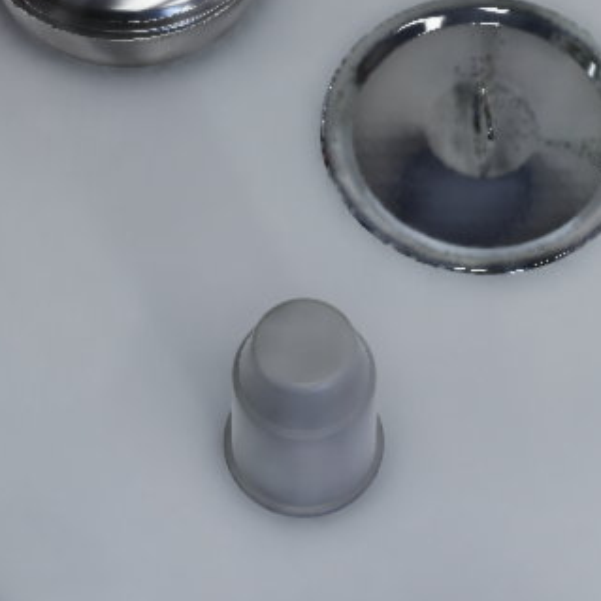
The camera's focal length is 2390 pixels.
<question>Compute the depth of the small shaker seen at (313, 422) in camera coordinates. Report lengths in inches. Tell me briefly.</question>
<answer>Looks like 25.2 inches.</answer>
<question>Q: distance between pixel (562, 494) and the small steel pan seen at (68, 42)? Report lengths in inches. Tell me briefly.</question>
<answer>Straight line: 8.1 inches.</answer>
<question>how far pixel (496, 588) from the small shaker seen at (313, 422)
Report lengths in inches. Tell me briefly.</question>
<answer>Estimated: 3.2 inches.</answer>
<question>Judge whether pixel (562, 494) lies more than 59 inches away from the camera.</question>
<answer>no</answer>
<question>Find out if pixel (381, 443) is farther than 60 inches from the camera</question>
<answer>no</answer>
